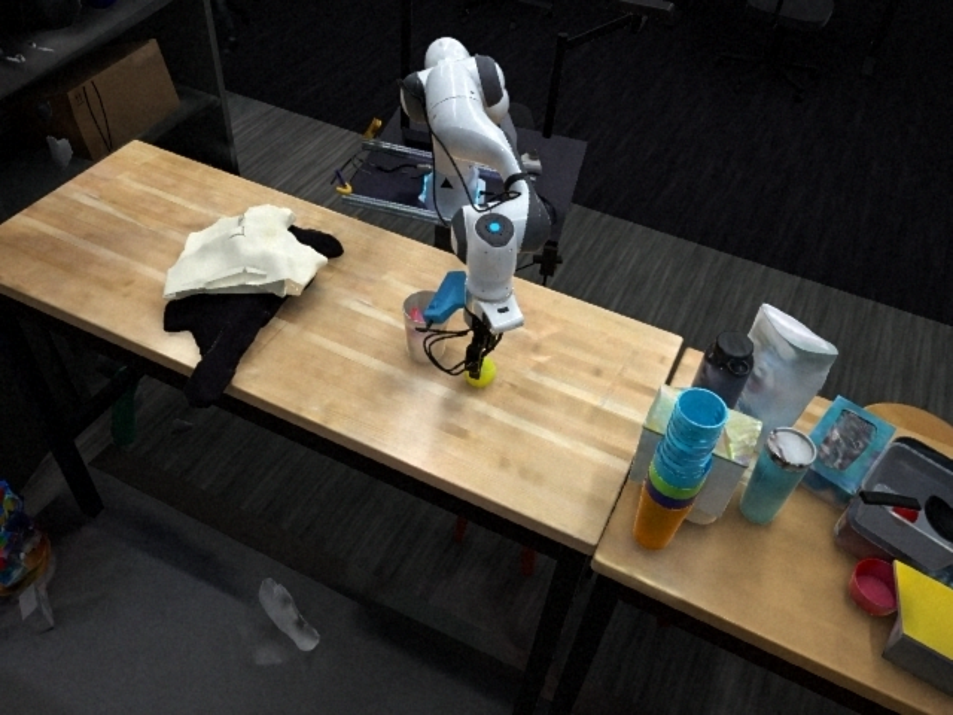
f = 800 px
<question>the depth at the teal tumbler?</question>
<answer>135 cm</answer>
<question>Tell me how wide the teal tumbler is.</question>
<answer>7 cm</answer>
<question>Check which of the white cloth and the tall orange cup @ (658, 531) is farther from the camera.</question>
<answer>The white cloth</answer>
